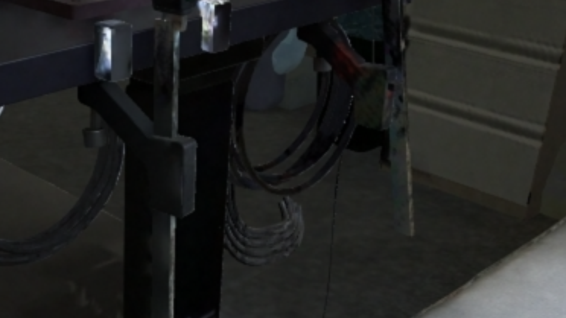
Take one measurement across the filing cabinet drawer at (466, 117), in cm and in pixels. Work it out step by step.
Real span ≈ 30.7 cm
Edges: (451, 180), (482, 53)
Span in pixels = √((482 - 451)² + (180 - 53)²) = 131 px
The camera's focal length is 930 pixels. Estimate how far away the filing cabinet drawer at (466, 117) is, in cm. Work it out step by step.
Depth = focal length × real span / span in pixels = 930 × 30.7 / 131 = 217.9 cm
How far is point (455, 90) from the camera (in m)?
2.13
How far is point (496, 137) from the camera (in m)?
2.08
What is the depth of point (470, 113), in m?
2.11
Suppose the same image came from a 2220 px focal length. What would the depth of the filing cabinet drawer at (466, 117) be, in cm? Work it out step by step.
Depth = focal length × real span / span in pixels = 2220 × 30.7 / 131 = 520.3 cm
